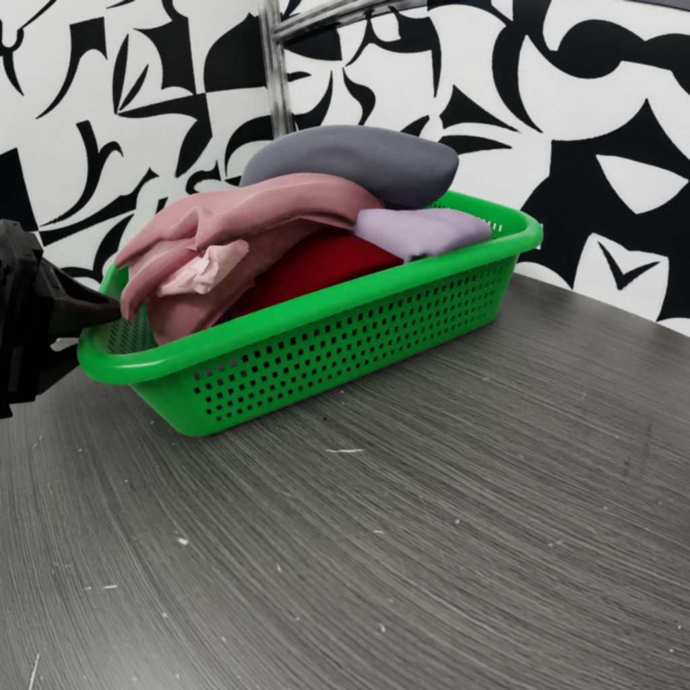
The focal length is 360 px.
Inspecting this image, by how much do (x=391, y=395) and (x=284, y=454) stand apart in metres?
0.089

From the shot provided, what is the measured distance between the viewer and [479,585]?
0.139m

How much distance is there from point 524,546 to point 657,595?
0.296 ft

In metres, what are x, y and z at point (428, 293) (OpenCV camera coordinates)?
(0.058, -0.036, 0.240)

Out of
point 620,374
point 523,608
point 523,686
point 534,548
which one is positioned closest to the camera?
point 523,686

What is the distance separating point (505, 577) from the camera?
0.140 m

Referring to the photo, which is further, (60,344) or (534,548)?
(60,344)

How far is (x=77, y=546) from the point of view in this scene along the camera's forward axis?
0.525 feet

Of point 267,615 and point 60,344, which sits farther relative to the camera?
point 60,344

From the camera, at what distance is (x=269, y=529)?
17.9cm

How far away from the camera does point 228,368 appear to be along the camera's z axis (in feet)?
0.650

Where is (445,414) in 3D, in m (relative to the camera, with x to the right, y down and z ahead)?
(0.070, 0.048, 0.238)

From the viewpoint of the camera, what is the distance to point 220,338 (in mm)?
166

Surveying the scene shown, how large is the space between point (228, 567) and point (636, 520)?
236 mm

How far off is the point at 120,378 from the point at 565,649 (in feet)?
0.838

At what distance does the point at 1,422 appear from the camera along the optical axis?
260 mm

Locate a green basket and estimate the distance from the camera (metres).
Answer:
(189, 414), 0.209 metres

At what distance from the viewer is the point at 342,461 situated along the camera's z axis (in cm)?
21.5
